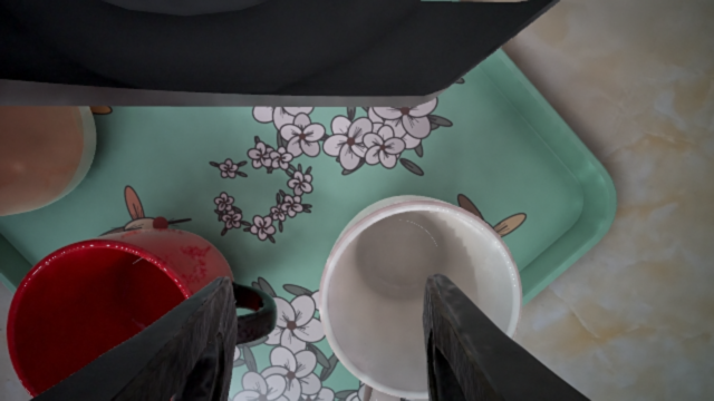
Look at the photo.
**Give me the range from the camera to point 479,130.**
11.1 in

**point 76,385 vs point 248,397, which is further away**
point 248,397

**I want to know how far point 225,159 is from the camera.**
11.2 in

**Please tell me the depth of point 308,270 as seen from the camera.**
11.4 in

